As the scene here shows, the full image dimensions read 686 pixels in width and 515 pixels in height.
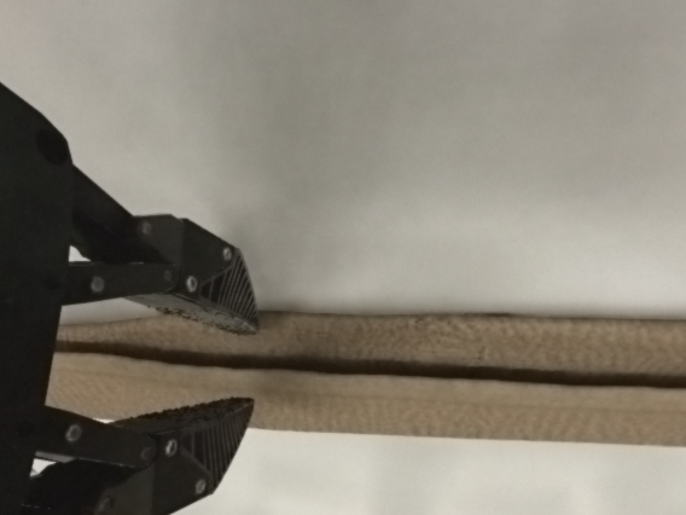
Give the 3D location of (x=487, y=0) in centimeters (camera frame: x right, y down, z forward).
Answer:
(4.2, -7.0, 11.8)

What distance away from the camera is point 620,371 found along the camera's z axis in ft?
0.554

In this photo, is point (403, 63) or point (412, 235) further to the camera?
point (412, 235)

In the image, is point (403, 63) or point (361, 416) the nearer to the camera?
point (403, 63)

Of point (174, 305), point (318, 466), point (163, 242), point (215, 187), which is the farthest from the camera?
point (318, 466)

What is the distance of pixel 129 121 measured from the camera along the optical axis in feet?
0.545

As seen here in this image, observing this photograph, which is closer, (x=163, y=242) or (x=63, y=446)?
(x=63, y=446)

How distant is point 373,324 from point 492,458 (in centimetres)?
16.8

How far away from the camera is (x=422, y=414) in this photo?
18.4 cm

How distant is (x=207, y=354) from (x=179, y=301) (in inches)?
3.83

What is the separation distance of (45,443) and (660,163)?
189 mm

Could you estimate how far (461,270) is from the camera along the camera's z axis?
0.173 meters

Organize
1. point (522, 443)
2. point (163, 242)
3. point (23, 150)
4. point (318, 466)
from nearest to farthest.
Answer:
point (23, 150), point (163, 242), point (522, 443), point (318, 466)

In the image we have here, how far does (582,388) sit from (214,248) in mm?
166

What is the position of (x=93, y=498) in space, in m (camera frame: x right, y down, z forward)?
(-0.059, 0.059, 0.096)

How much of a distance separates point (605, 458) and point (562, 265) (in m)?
0.187

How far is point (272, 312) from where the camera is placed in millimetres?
210

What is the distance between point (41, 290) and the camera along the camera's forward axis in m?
0.074

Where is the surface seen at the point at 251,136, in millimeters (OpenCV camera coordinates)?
(-31, -41, 158)

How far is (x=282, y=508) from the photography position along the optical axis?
15.98 inches

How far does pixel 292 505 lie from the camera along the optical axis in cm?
39.6

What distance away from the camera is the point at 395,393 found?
0.184m

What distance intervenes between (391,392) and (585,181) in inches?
4.79
